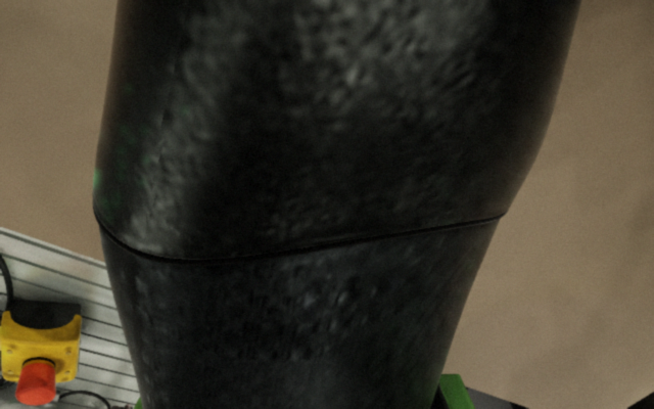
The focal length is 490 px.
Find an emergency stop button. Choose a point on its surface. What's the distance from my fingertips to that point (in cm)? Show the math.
Where the fingertips would meet: pixel (305, 383), depth ≈ 15.5 cm
Emergency stop button: pixel (25, 342), depth ≈ 52.2 cm
Forward = object depth - fingertip depth = 52.2 - 15.5 = 36.7 cm
Right of the fingertips ≈ -31.5 cm
Down from the fingertips ≈ 9.0 cm
Total distance = sqrt(forward^2 + right^2 + down^2) = sqrt(36.7^2 + (-31.5)^2 + 9.0^2) = 49.2 cm
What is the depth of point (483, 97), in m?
0.06
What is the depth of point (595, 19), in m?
0.32
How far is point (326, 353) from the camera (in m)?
0.08
